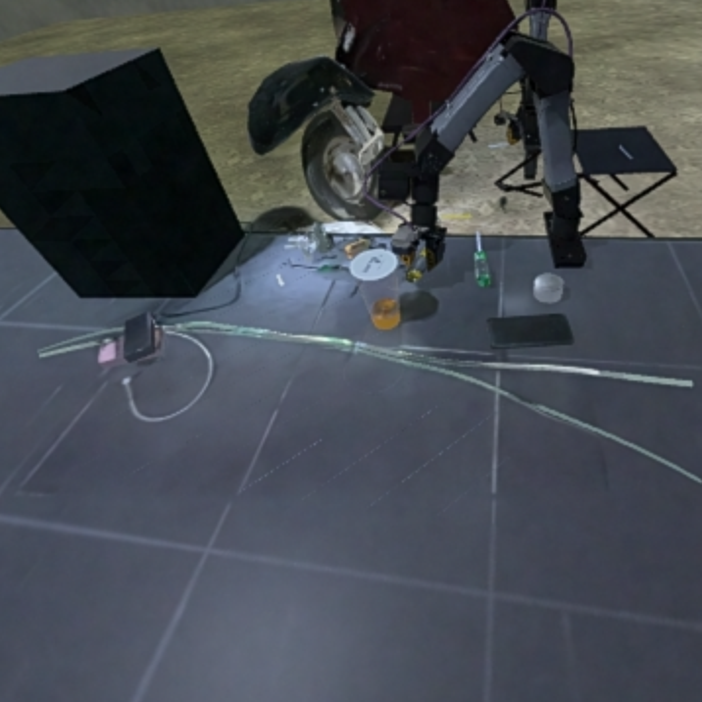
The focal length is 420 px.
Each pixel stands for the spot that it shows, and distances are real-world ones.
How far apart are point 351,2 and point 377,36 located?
125mm

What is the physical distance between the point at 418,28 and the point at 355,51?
236 mm

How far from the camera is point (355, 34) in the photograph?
4.373 feet

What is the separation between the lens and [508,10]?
3.787 ft

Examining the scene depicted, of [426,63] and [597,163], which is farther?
[426,63]

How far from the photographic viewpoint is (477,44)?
1219 millimetres

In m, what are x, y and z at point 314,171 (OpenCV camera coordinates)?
(-0.104, -0.537, 1.253)

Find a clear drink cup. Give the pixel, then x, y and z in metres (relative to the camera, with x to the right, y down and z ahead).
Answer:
(373, 285), at (0.043, -0.121, 0.763)

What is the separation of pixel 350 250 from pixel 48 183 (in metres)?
0.582

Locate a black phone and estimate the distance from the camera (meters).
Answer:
(546, 330), 0.756 meters

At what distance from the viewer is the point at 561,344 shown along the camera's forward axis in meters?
0.733

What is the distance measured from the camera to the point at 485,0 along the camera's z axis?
114.9 cm

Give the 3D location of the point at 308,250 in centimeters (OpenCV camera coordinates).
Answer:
(-9.6, -24.4, 102.5)

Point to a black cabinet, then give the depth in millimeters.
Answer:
(148, 232), 926 millimeters

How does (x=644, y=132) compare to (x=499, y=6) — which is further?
(x=499, y=6)

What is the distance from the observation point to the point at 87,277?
3.523ft

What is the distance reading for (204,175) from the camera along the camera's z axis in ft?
3.386

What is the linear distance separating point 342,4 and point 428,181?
36.17 inches

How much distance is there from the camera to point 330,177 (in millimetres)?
1296

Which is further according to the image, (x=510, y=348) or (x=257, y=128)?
(x=257, y=128)
